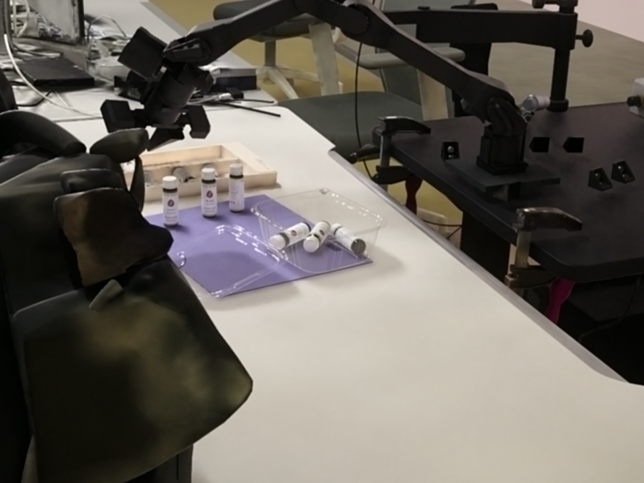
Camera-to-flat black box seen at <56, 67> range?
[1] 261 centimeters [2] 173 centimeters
[1] 261 centimeters

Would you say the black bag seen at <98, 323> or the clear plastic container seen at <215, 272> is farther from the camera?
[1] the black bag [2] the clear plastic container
[2] the clear plastic container

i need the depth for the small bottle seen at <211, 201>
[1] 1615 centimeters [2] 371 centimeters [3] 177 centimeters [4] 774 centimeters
[3] 177 centimeters

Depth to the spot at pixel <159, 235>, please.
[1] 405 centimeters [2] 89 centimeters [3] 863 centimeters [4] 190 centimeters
[2] 89 centimeters

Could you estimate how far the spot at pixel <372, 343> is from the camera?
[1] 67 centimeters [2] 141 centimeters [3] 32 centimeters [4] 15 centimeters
[2] 141 centimeters

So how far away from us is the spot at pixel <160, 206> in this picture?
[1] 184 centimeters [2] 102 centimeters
[1] 184 centimeters

